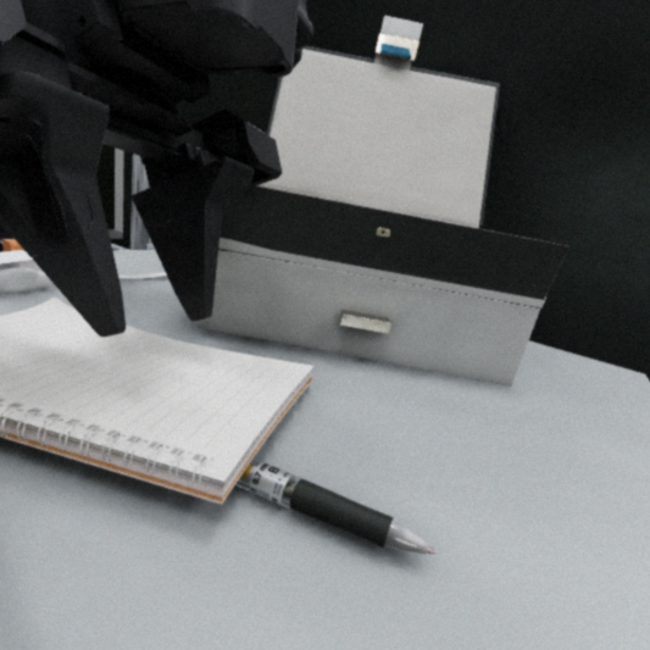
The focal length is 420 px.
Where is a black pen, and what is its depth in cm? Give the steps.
Position in the image: (311, 505)
Endpoints: (332, 526), (345, 497)
Apparent size = √((345 - 332)² + (526 - 497)²) = 32 px
True size ≈ 1.1 cm
Depth = focal length · true size / apparent size = 420 · 1.1 / 32 = 14.4 cm
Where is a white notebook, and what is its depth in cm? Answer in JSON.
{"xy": [21, 376], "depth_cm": 18.0}
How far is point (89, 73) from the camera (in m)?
0.140
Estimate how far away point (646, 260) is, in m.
0.459
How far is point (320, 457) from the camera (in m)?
0.195
